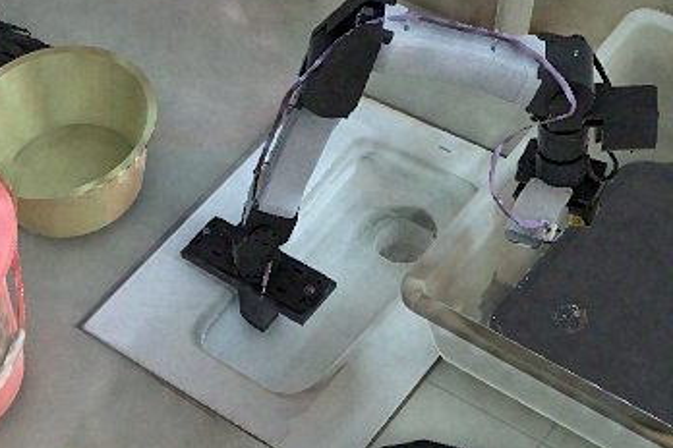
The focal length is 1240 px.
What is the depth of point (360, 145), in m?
1.866
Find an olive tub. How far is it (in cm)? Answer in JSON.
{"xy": [80, 161], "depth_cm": 188.5}
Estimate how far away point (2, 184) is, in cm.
152.0
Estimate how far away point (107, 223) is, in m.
1.797
